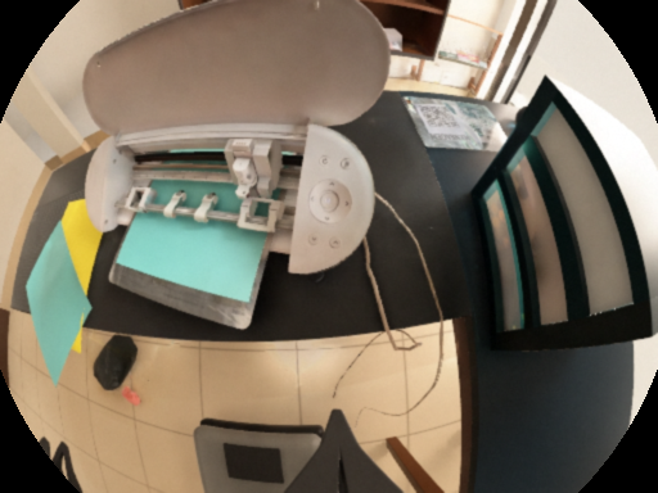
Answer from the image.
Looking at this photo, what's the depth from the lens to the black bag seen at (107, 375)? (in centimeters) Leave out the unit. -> 74.2
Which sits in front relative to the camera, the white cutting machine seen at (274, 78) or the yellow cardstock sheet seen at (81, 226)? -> white cutting machine
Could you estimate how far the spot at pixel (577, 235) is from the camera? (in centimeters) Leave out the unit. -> 12.5
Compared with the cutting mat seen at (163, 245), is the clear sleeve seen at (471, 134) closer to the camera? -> No.
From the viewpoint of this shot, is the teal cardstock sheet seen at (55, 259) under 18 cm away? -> No.
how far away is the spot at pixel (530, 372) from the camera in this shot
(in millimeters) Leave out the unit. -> 217
